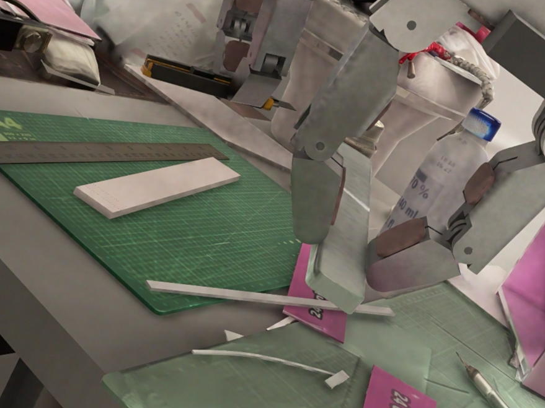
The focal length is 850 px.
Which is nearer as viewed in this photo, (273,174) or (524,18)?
(524,18)

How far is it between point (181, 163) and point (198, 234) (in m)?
0.127

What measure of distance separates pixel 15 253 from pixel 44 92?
10.82 inches

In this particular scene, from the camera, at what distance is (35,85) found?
2.286 feet

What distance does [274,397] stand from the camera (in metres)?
0.444

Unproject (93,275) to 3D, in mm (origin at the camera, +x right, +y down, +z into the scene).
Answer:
(-99, 40, 469)

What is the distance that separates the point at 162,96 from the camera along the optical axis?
0.850 m

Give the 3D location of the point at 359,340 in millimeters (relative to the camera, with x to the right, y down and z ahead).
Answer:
(58, 91, 562)

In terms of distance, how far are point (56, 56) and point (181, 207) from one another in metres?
0.302

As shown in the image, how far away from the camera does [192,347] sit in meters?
0.454

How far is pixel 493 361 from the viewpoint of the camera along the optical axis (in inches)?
25.54

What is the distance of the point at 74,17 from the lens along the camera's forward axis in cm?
94.0

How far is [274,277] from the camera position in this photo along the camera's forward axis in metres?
0.583

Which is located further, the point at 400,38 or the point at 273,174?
the point at 273,174

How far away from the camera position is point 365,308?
59.8cm

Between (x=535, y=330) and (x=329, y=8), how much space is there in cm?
35.5

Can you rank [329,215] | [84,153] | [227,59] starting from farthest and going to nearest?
1. [227,59]
2. [84,153]
3. [329,215]
